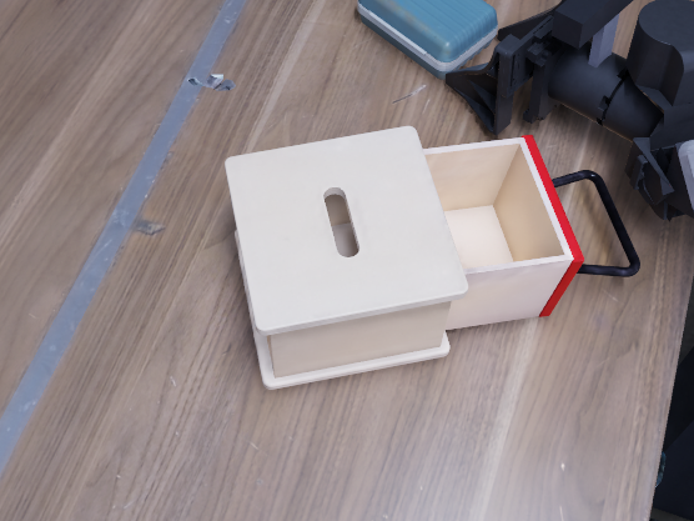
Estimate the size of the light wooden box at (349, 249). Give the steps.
Physical span ~ 18.1 cm
Edge pixels: (328, 140), (372, 369)
Span in the image = sqrt((372 - 328)**2 + (369 - 140)**2) = 233 px
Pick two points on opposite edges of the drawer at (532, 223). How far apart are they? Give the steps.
Physical span ~ 14.3 cm
Edge pixels: (520, 136), (545, 316)
Span in the image = sqrt((545 - 520)**2 + (316 - 136)**2) = 182 px
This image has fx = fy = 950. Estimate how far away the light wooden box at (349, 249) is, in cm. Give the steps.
Distance = focal length * physical span / span in the image = 950 * 18.1 / 233 = 73.8 cm
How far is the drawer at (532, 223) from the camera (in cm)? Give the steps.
Distance = focal length * physical span / span in the image = 950 * 14.3 / 182 = 74.6 cm
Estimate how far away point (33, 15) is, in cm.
97.2
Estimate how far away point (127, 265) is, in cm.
80.9
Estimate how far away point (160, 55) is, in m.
0.936
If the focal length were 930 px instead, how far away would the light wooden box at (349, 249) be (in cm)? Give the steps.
Distance = focal length * physical span / span in the image = 930 * 18.1 / 233 = 72.2 cm
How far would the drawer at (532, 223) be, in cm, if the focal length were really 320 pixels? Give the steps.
Distance = focal length * physical span / span in the image = 320 * 14.3 / 182 = 25.1 cm
